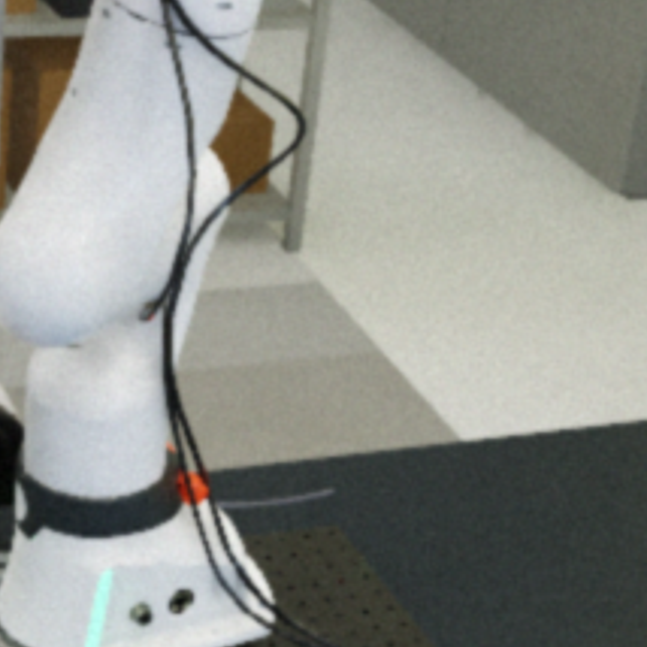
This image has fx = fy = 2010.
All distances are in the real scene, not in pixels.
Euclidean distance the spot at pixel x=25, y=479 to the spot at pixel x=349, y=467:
0.55m
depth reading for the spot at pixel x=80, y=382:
1.48m
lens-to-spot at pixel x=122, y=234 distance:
1.37m
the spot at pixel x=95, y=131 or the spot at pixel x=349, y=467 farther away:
the spot at pixel x=349, y=467
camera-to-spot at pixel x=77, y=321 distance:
1.37m
